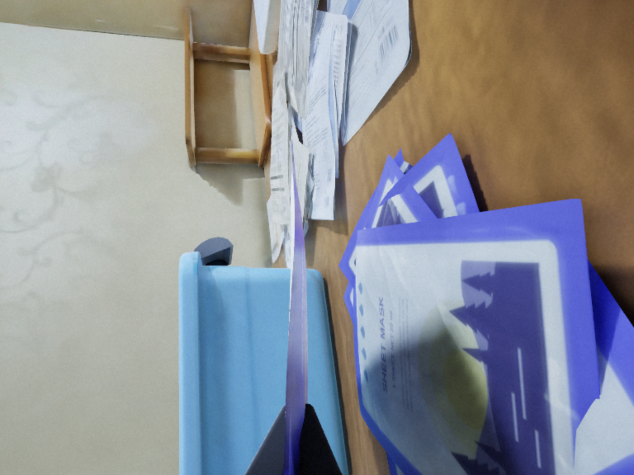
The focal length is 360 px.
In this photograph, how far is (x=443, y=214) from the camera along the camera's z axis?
0.150 meters

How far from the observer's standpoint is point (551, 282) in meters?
0.096

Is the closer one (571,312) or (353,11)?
(571,312)

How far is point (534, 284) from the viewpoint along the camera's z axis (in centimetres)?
10.0

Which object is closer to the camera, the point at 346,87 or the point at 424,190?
the point at 424,190

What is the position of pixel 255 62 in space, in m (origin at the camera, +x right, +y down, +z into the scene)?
(-0.120, -0.341, 0.695)

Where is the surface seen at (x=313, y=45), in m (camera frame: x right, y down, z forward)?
(-0.003, -0.178, 0.331)

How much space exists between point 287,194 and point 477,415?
322 millimetres

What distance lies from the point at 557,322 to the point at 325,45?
267mm

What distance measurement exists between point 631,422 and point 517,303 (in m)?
0.036

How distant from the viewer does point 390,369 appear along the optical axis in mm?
182

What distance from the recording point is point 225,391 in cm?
27.7

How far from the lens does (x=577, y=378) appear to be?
3.61 inches

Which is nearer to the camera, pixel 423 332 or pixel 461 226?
pixel 461 226

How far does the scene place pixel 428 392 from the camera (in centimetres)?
15.0

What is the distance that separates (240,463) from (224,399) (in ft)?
0.152

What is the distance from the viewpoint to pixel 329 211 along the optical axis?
11.44 inches

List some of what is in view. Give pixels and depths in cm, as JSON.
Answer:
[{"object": "purple packet", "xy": [410, 212], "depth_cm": 17.0}, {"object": "silver packet", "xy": [278, 104], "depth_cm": 43.3}, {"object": "pale packet", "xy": [321, 167], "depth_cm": 31.4}, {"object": "wooden desk stand", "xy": [210, 49], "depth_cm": 76.1}]
